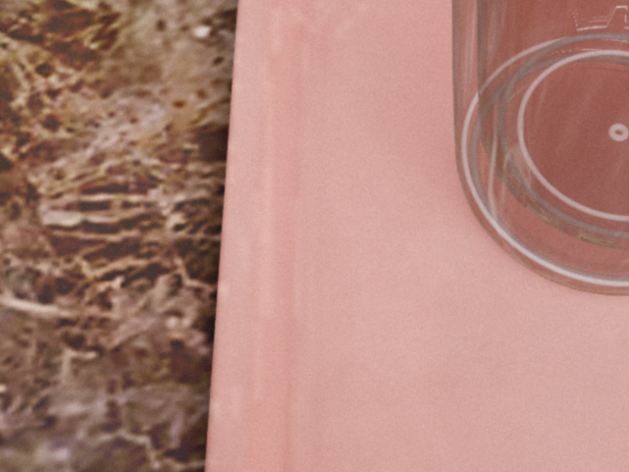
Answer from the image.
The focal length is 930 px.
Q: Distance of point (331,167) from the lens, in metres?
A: That's 0.170 metres.
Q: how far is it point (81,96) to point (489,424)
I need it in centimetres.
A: I'd say 9.9 centimetres.
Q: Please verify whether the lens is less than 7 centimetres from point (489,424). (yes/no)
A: no
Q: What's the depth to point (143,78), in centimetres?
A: Somewhere near 18.4 centimetres.
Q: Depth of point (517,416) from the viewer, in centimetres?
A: It's 14.9 centimetres away.
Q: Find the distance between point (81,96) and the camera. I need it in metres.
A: I'd estimate 0.182 metres.
